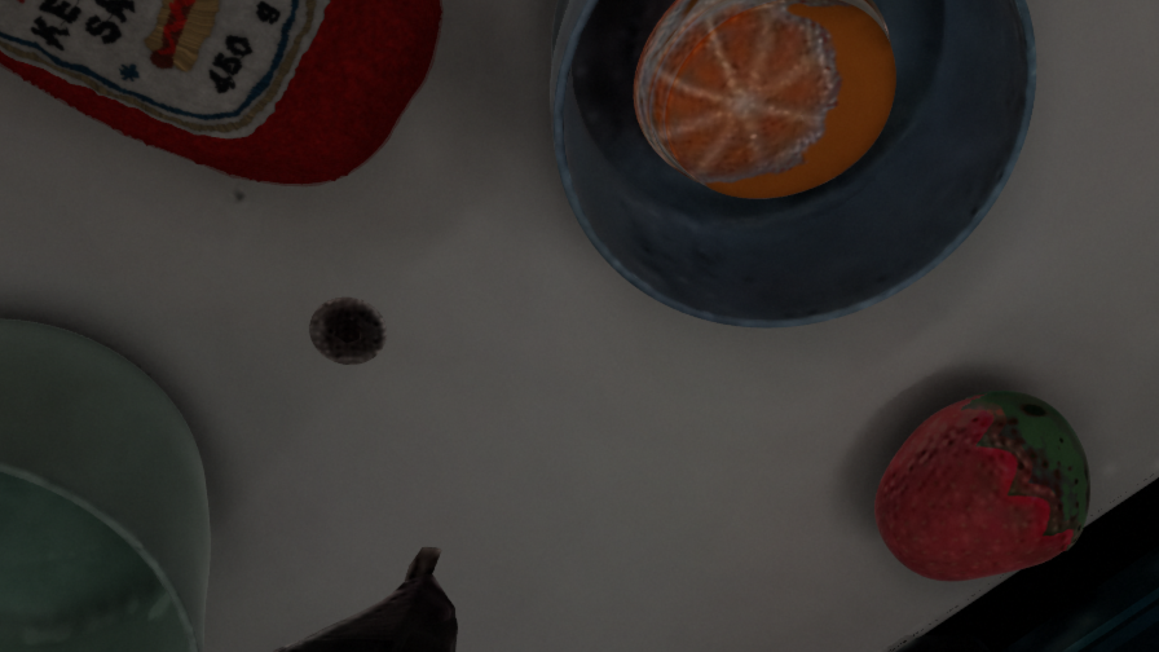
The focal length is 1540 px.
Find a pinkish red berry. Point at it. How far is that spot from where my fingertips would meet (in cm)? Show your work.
Where the fingertips would meet: at (801, 617), depth ≈ 19.3 cm
Pinkish red berry: at (1025, 462), depth ≈ 42.1 cm
Ahead = object depth - fingertip depth = 42.1 - 19.3 = 22.8 cm
Right of the fingertips ≈ 10.6 cm
Down from the fingertips ≈ 0.8 cm
Straight-line distance = sqrt(ahead^2 + right^2 + down^2) = sqrt(22.8^2 + 10.6^2 + 0.8^2) = 25.2 cm
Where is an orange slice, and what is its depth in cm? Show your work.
Position in the image: (731, 93)
Edges: (657, 22), (879, 133)
Size in pixels = sqrt((879 - 657)^2 + (133 - 22)^2) = 248 px
Actual size ≈ 6.2 cm
Depth = focal length * actual size / size in pixels = 1540 * 6.2 / 248 = 38.5 cm
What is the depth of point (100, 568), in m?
0.458
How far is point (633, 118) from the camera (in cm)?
40.9
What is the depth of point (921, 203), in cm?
39.0
